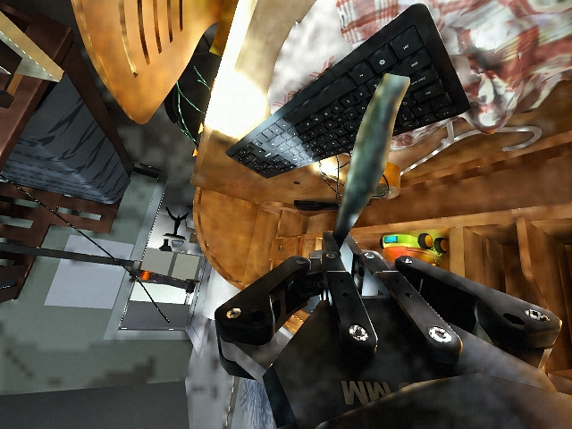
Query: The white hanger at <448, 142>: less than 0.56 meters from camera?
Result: yes
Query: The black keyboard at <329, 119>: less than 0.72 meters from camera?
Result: yes
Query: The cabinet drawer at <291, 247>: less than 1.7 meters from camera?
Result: yes
